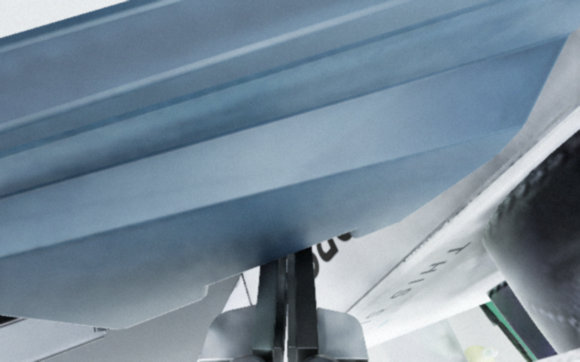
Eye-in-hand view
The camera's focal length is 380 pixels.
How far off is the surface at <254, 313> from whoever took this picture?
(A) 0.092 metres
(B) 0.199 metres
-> A
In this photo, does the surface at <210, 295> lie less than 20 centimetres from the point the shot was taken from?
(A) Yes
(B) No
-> B
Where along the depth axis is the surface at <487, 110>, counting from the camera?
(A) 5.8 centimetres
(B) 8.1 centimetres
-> B
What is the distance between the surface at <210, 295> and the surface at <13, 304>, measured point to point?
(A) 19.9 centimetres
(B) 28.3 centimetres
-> B
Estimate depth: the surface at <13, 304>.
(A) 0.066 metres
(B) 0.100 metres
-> A
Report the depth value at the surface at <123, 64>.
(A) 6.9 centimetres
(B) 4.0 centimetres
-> B
